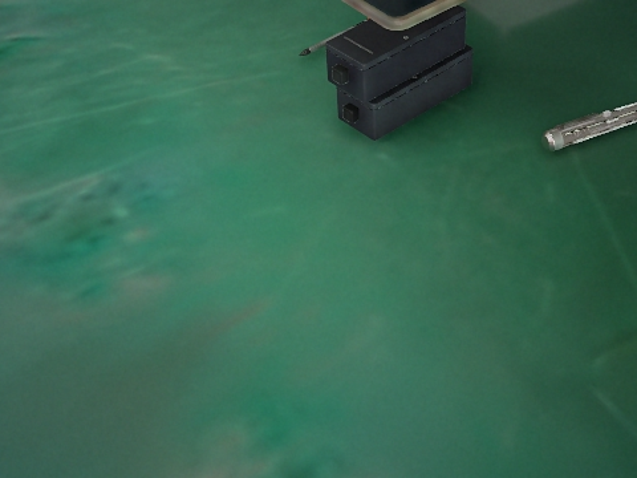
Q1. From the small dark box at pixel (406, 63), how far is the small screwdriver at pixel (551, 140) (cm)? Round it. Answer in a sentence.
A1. distance from the small dark box at pixel (406, 63) to the small screwdriver at pixel (551, 140) is roughly 12 centimetres

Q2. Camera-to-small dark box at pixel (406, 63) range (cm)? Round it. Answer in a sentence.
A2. Relative to the camera, the small dark box at pixel (406, 63) sits at a depth of 83 centimetres.

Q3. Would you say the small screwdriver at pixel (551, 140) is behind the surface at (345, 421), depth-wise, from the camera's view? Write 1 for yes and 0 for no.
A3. 1

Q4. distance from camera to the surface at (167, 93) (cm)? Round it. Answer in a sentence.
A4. The surface at (167, 93) has a depth from the camera of 91 centimetres.

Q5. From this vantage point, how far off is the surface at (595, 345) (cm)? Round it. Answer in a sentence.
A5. The camera sees the surface at (595, 345) at a depth of 69 centimetres.

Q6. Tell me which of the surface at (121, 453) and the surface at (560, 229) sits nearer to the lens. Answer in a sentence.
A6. Checking the surface at (121, 453) against the surface at (560, 229), the one with less depth is the surface at (121, 453).

